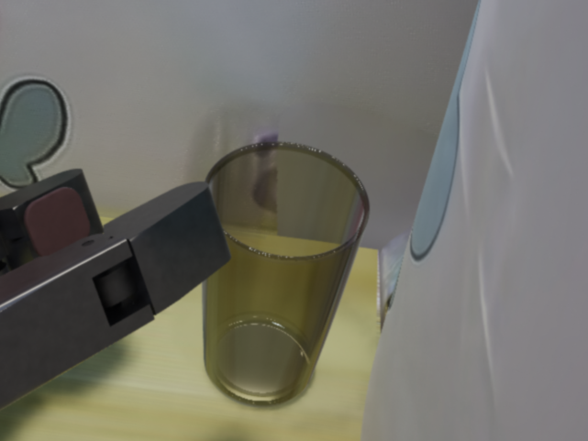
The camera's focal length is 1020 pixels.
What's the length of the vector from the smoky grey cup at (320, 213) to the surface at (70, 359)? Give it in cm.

They're about 21 cm apart.

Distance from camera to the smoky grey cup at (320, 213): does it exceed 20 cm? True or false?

True.

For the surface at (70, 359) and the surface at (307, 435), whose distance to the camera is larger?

Probably the surface at (307, 435).

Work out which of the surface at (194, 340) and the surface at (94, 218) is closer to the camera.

It looks like the surface at (94, 218) is nearer.

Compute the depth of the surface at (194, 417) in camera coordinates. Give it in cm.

The depth is 56 cm.

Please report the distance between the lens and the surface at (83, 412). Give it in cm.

About 56 cm.

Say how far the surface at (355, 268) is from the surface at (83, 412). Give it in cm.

My estimate is 20 cm.

